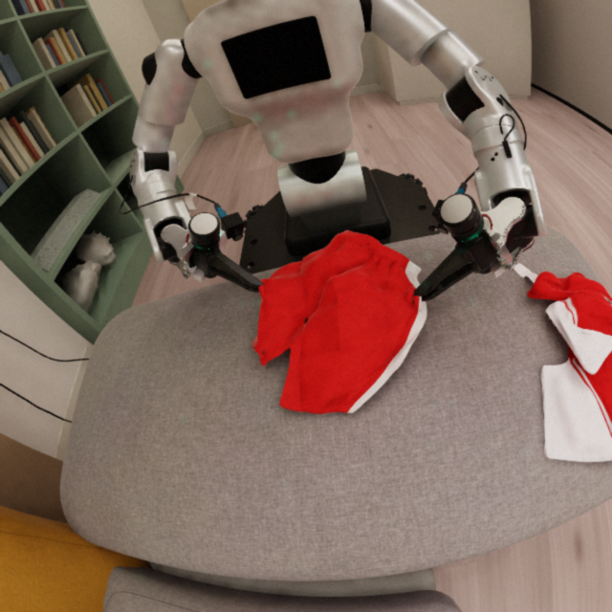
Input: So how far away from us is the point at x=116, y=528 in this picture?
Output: 13.9 inches
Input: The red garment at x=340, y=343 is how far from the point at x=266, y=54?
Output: 15.5 inches
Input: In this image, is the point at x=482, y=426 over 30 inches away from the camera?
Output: no
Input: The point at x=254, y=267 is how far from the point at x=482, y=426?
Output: 29.6 inches
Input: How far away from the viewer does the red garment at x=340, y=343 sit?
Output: 14.7 inches
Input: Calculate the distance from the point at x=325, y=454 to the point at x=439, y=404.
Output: 5.9 inches
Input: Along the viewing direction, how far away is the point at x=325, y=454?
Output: 13.6 inches
